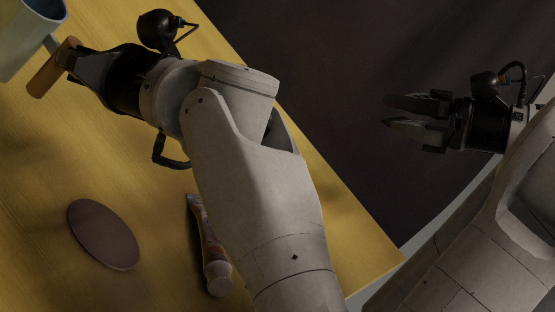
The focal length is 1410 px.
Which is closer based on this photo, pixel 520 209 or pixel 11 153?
pixel 520 209

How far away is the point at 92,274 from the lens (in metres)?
1.51

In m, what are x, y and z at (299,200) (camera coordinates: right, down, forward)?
(0.021, 0.041, 1.322)

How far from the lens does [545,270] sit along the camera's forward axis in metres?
1.22

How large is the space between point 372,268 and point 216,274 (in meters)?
0.43

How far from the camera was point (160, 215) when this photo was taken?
1.69 m

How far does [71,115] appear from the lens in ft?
5.59

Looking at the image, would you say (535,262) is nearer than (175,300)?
Yes

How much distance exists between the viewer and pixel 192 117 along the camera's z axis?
134.7 centimetres

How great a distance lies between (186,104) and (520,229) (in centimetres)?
34.6

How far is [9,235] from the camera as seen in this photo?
1451mm

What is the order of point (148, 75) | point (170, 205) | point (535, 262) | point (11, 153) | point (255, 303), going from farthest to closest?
point (170, 205) → point (11, 153) → point (148, 75) → point (255, 303) → point (535, 262)

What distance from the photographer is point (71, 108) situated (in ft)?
5.62

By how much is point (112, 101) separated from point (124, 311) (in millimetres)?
227

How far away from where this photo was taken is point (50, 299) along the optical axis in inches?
56.23

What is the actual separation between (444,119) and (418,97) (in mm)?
51

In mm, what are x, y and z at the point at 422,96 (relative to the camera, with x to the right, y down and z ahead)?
(207, -85, 2012)
